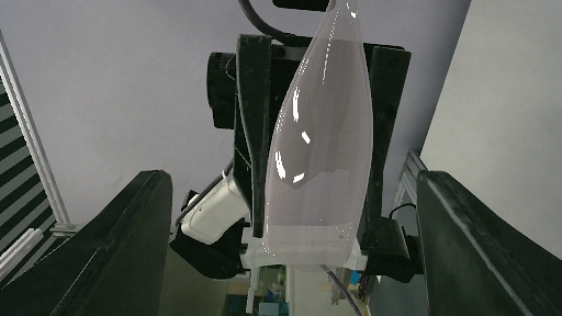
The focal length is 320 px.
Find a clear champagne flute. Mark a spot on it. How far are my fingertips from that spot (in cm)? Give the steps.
Where the fingertips would meet: at (294, 203), depth ≈ 11.1 cm
Clear champagne flute: at (324, 93), depth ≈ 13.9 cm
Ahead = object depth − fingertip depth = 13.9 − 11.1 = 2.8 cm
Right of the fingertips ≈ 1.4 cm
Down from the fingertips ≈ -4.4 cm
Straight-line distance = √(ahead² + right² + down²) = √(2.8² + 1.4² + (-4.4)²) = 5.4 cm
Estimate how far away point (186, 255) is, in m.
0.467
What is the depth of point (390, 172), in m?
0.796
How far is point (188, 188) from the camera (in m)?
0.837
